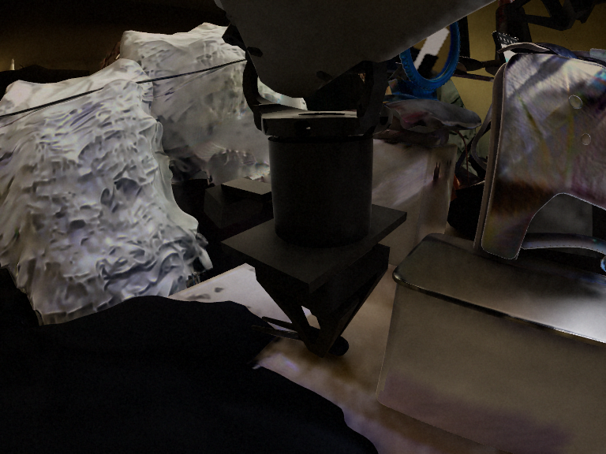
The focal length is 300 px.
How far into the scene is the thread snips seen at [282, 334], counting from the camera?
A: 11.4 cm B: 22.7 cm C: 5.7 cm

B

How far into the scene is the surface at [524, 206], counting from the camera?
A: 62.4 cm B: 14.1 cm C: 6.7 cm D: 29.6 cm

B

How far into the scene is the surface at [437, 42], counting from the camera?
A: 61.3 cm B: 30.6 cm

B

